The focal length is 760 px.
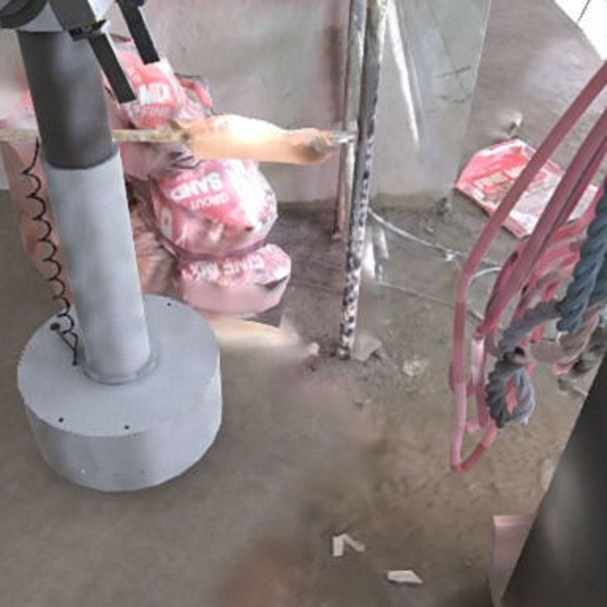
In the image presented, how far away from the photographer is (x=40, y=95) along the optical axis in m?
1.37

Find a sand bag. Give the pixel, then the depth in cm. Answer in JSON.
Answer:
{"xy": [201, 209], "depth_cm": 222.9}

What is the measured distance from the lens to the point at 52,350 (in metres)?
1.93

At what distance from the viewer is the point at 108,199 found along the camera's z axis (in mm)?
1531

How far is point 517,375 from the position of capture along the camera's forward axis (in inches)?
51.86

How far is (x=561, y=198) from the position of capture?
1.00m

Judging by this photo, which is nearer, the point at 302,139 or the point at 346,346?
the point at 302,139

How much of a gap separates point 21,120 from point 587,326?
75.84 inches

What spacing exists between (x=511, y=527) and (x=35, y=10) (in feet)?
3.86

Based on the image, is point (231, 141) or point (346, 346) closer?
point (231, 141)

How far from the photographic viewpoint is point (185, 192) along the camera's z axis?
2.24 m

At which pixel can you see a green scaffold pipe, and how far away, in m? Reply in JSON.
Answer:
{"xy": [375, 26], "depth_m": 1.631}

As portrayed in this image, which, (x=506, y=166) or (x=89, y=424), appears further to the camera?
(x=506, y=166)

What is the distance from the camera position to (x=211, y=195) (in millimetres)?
2249

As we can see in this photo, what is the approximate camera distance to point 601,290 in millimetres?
1015

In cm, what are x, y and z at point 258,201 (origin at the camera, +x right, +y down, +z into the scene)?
(-13.9, -31.2, 232.2)

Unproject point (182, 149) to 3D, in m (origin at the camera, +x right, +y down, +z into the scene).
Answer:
(-0.361, -0.459, 2.250)

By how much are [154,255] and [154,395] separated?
0.64 m

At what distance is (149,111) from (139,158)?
156 millimetres
